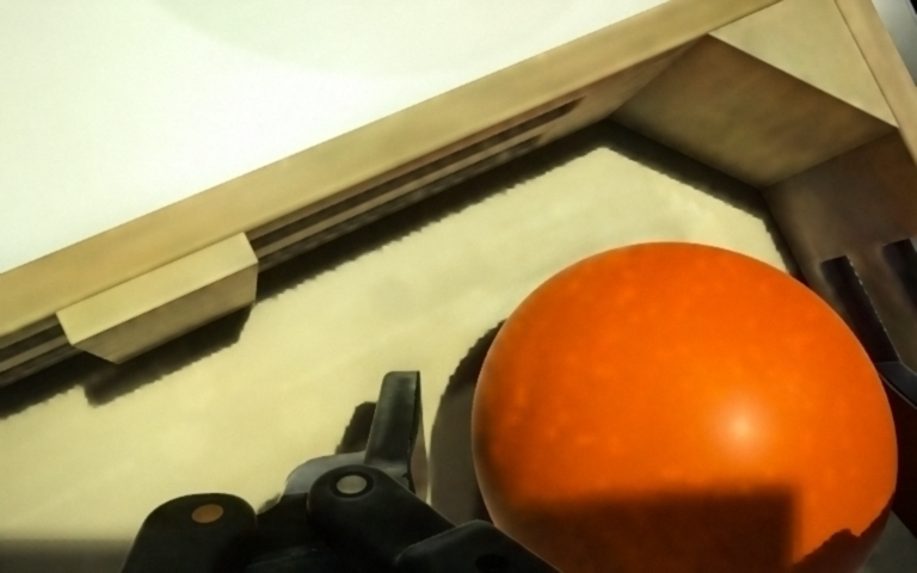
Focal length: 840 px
> Lateral offset direction of point (751, 236) relative to the TCP: left or right?
right
> Current distance from fingertips to point (117, 35), in millimetres? Write numbers in words.
one hundred thirty-three millimetres
> I need the approach-axis distance from the fingertips to point (166, 143). (Unit: millimetres) Write numbers in words.
twenty-eight millimetres
> Point (166, 143) — how much sideways and how much up or down to line up, in millimetres? Write numbers in words.
ninety-eight millimetres left / forty-four millimetres up
